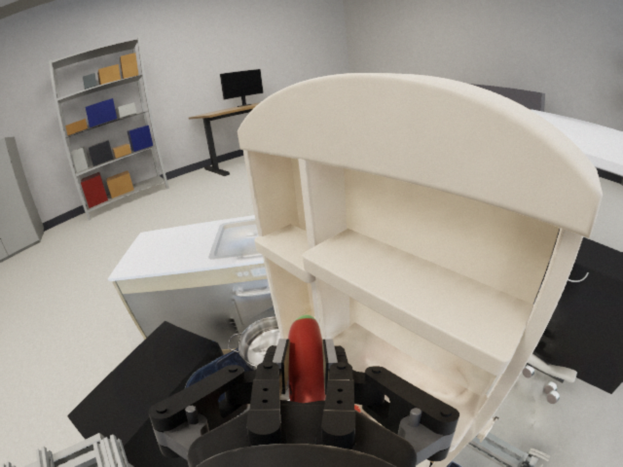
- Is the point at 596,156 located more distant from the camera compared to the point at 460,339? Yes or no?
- yes
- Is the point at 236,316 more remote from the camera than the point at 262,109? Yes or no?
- yes
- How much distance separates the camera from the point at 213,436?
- 0.089 m
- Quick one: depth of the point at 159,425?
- 0.092 m
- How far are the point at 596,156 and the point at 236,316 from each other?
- 1.125 m
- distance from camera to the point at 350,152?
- 0.142 m
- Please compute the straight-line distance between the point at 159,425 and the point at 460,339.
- 0.133 m
